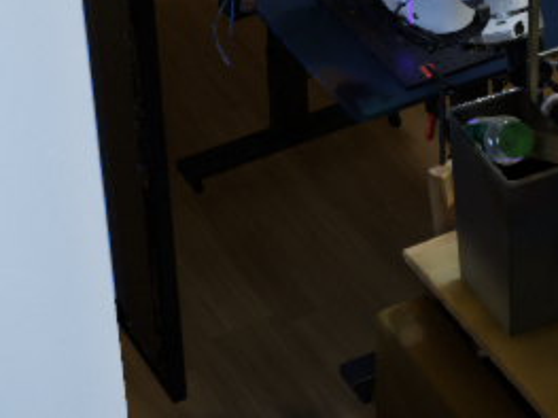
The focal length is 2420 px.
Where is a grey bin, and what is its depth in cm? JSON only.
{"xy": [533, 257], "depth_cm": 399.7}
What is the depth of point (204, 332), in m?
5.254
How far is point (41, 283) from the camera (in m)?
3.081
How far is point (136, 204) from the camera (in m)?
3.043
